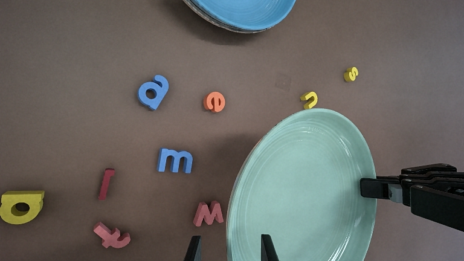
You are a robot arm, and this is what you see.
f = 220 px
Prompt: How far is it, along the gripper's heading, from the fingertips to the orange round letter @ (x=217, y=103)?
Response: 12.0 cm

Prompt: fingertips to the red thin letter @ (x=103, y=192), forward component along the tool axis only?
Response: 5.9 cm

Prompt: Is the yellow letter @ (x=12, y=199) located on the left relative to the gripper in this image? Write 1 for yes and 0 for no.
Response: 1

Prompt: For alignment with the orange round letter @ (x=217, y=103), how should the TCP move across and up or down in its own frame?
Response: 1.7 cm to the left / 10.9 cm up

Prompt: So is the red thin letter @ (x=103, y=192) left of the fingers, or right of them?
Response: left

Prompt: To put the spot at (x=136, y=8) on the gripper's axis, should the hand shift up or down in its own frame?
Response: up

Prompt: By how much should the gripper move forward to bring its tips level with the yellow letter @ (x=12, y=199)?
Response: 2.8 cm

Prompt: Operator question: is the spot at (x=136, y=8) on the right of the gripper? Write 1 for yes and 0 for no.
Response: 0

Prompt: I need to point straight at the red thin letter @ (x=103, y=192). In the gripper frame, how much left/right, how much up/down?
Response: 12.4 cm to the left / 2.0 cm up

